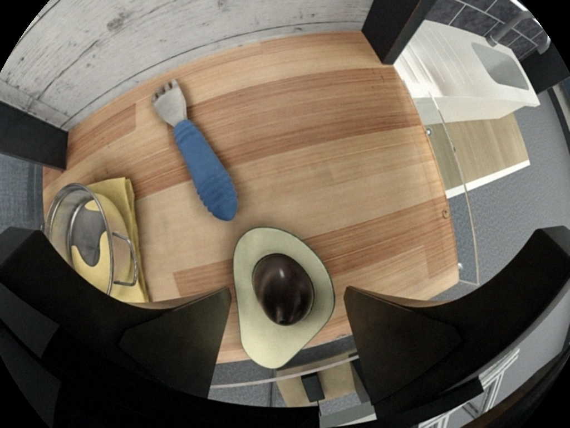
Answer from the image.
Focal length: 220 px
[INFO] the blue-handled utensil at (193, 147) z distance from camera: 13.5 cm.
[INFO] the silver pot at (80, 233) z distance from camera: 13.3 cm.
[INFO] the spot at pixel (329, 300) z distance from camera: 11.6 cm.
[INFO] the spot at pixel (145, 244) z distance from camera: 14.2 cm.
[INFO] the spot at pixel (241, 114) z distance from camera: 14.7 cm.
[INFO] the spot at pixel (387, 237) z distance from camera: 14.4 cm.
